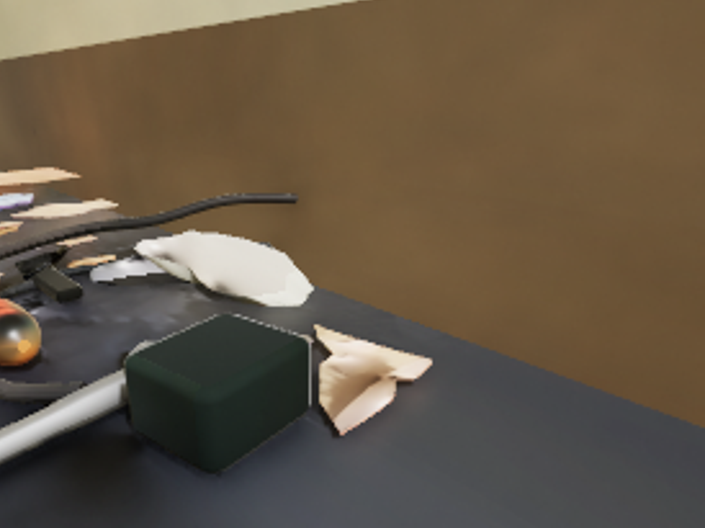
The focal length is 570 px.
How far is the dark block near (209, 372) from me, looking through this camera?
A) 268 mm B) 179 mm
B)
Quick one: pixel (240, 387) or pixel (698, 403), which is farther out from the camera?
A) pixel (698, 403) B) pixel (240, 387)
A)
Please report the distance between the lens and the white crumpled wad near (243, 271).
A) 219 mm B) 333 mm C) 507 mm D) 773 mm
B)
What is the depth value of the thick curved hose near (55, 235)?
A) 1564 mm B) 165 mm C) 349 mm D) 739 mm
C)
